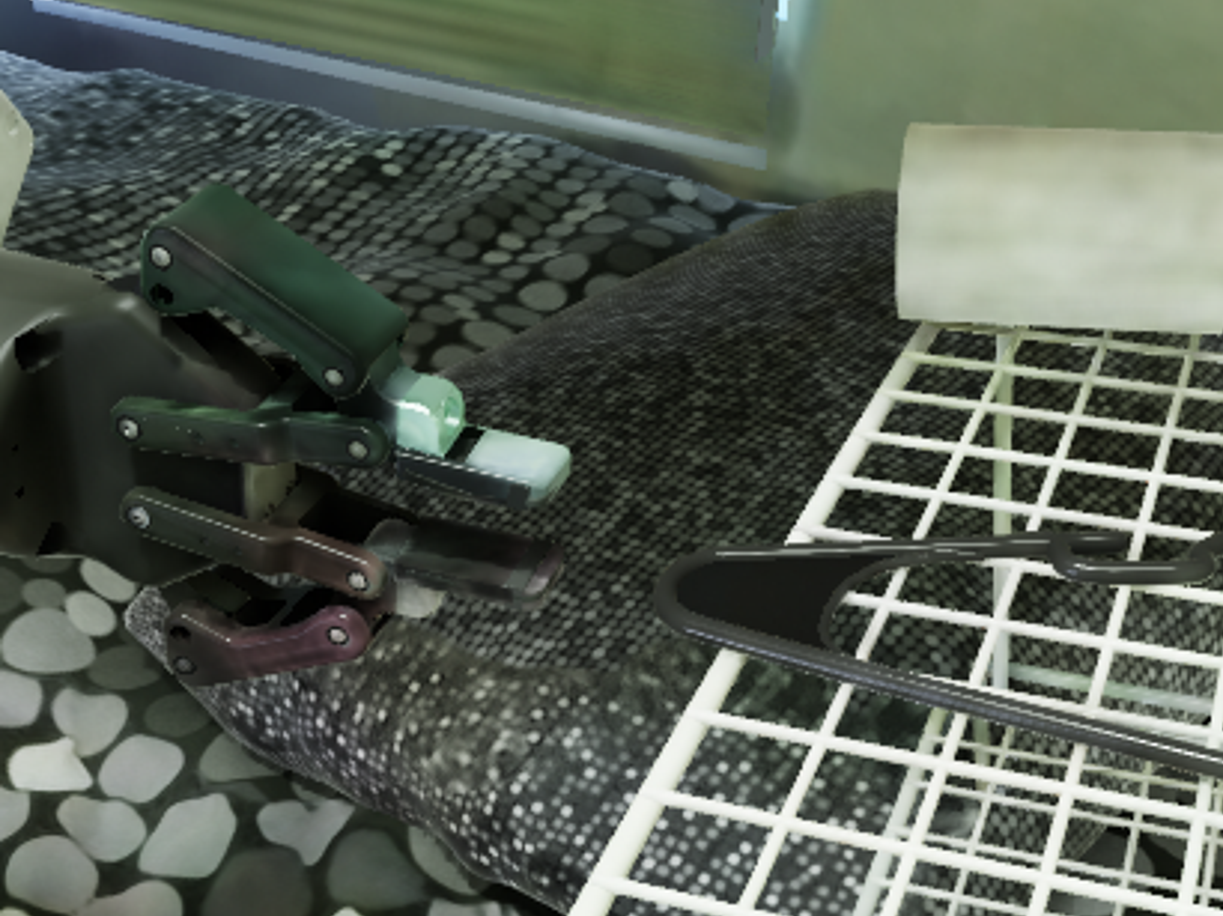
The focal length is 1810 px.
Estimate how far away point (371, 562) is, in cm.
44.0
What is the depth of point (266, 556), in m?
0.440
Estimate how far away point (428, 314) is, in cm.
127.3
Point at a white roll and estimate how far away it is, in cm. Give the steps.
Location: (1132, 237)
Edges: (1208, 333), (1215, 134)
Apparent size = √((1215 - 1208)² + (333 - 134)²) = 199 px
Real size ≈ 6.0 cm
Distance = focal length · real size / apparent size = 1810 · 6.0 / 199 = 54.6 cm
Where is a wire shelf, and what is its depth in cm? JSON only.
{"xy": [612, 869], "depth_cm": 36.0}
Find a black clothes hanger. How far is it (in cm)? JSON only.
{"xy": [791, 604], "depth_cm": 43.1}
